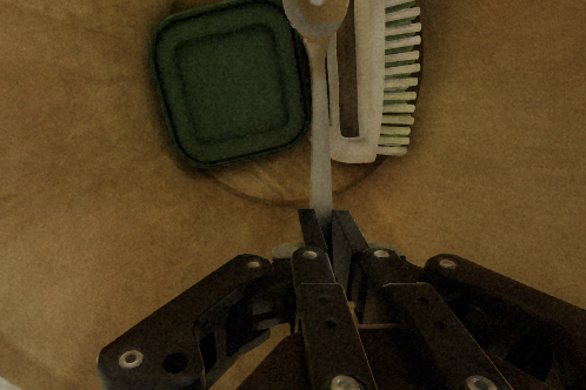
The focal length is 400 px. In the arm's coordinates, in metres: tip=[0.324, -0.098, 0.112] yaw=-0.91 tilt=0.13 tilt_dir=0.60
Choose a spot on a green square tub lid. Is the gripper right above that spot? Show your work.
Green square tub lid: pixel (257, 80)
Spot straight below the gripper: (294, 184)
Offset right in the image: about -0.025 m
Offset up in the image: about 0.062 m
Image right, in the arm's axes = (cos(yaw), sin(yaw)) = (cos(-0.91), sin(-0.91)) = (0.614, -0.790)
Image up, in the arm's axes = (-sin(yaw), cos(yaw)) = (0.790, 0.614)
Move = offset right * image right + offset up * image up = -0.025 * (0.614, -0.790) + 0.062 * (0.790, 0.614) = (0.034, 0.058) m
Target = tip + move = (0.324, -0.098) + (0.034, 0.058) = (0.358, -0.040) m
Length of the move = sqrt(0.034^2 + 0.058^2) = 0.067 m
Lined up (within 0.02 m)? 0.067 >= 0.02, so no
